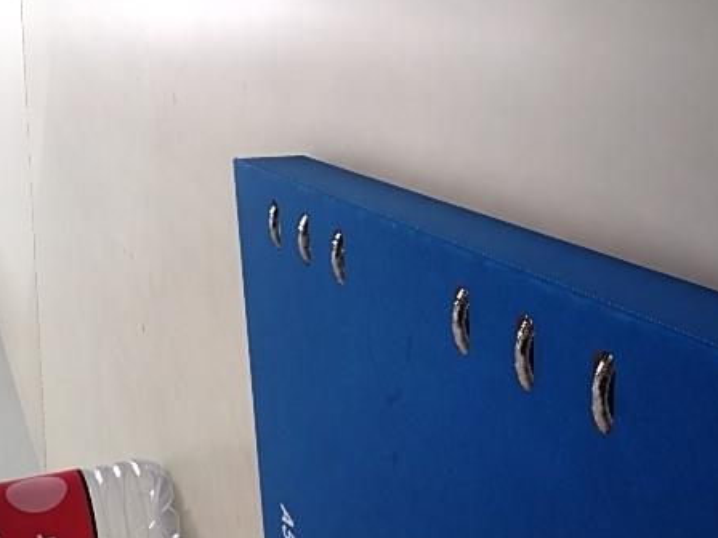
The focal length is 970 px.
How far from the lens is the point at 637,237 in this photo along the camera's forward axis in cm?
15.7

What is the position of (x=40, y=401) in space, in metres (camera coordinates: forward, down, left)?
(0.905, 0.123, 0.294)

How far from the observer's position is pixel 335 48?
254mm

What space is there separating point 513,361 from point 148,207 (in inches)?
12.84

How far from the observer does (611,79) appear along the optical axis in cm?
15.9

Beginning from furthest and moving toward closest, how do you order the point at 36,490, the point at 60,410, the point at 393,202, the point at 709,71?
1. the point at 60,410
2. the point at 36,490
3. the point at 393,202
4. the point at 709,71

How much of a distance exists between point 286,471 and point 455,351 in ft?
0.373

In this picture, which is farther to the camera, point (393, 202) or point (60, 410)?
point (60, 410)

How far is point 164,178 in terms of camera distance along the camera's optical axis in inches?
16.64

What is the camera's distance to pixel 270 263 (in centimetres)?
25.4

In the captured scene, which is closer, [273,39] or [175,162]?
[273,39]

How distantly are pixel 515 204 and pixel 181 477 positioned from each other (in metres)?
0.305

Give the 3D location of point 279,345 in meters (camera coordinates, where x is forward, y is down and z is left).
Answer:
(0.258, 0.020, 0.021)

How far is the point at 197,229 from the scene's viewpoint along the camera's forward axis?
1.261ft

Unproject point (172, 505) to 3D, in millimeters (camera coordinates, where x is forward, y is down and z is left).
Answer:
(472, 115, 91)

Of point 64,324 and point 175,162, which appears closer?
point 175,162

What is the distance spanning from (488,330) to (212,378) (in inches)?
9.57

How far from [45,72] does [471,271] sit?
0.581 m

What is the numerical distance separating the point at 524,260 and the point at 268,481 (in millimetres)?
154

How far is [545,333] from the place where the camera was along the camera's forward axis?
0.145 m

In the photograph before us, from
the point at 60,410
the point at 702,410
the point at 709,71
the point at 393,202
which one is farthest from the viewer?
the point at 60,410

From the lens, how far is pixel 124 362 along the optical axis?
540 millimetres

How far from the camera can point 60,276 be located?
71.5 cm
